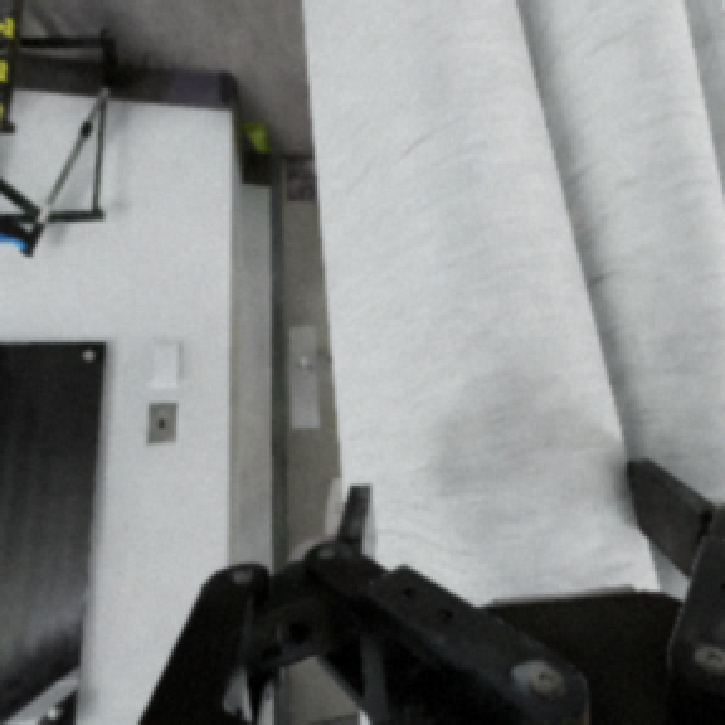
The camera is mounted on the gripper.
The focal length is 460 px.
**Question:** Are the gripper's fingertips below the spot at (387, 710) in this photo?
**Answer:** No.

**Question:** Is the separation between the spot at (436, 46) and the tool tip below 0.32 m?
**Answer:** Yes.

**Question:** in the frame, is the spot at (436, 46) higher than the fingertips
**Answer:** Yes.

